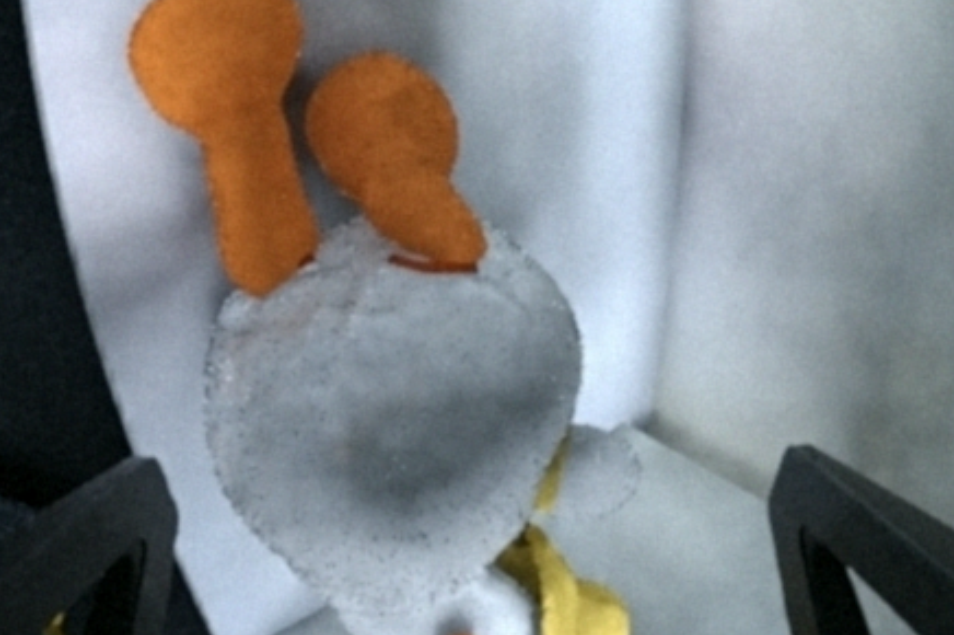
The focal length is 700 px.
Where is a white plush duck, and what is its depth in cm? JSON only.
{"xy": [373, 417], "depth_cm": 10.6}
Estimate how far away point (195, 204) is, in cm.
13.7
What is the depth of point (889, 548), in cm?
6.6
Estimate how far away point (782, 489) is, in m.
0.10
